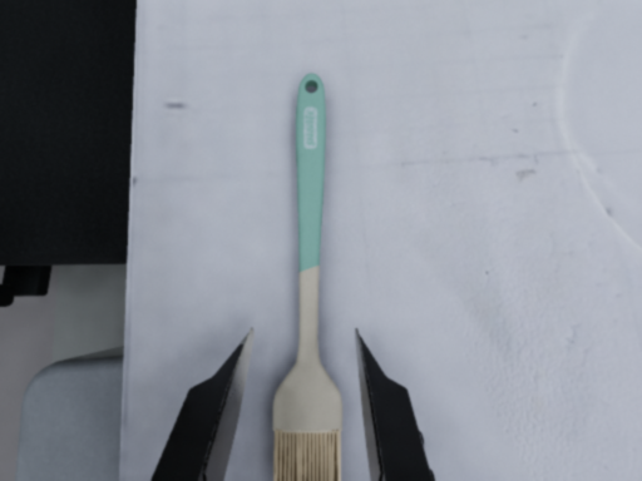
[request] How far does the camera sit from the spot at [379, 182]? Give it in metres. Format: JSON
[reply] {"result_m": 0.168}
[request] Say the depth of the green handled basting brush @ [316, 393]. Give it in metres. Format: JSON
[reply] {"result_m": 0.142}
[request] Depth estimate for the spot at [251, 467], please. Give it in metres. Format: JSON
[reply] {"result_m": 0.144}
